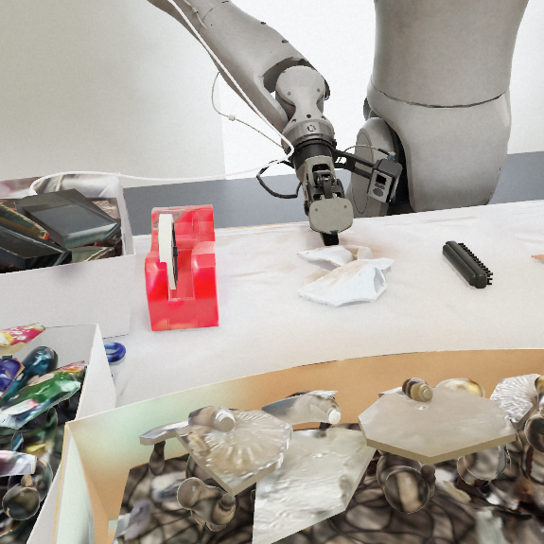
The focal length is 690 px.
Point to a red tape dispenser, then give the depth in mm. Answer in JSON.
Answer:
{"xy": [189, 294], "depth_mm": 807}

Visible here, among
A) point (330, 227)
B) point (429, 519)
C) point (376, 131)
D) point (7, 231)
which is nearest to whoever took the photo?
point (429, 519)

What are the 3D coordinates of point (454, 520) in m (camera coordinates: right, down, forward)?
(0.116, 0.158, 0.433)

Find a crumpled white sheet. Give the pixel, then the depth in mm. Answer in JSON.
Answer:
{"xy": [341, 287], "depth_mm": 817}

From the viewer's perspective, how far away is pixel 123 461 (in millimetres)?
504

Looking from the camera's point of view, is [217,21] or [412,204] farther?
[412,204]

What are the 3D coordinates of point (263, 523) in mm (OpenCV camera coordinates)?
(-5, 146, 398)

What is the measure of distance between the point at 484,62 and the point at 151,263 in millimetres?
594

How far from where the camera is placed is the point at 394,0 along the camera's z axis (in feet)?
3.206

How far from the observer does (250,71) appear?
1027 mm

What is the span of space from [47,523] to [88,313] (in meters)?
0.337

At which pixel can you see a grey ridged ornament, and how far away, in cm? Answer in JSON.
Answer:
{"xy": [219, 430], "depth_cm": 45.6}

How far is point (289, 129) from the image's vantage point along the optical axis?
0.997 m

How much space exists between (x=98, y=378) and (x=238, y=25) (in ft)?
2.169

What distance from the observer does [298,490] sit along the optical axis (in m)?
0.425

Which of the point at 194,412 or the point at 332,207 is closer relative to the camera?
the point at 194,412

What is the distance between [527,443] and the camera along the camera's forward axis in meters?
0.472

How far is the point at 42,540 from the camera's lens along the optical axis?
42.5cm

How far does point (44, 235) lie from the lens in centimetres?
77.6

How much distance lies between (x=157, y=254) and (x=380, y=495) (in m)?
0.424
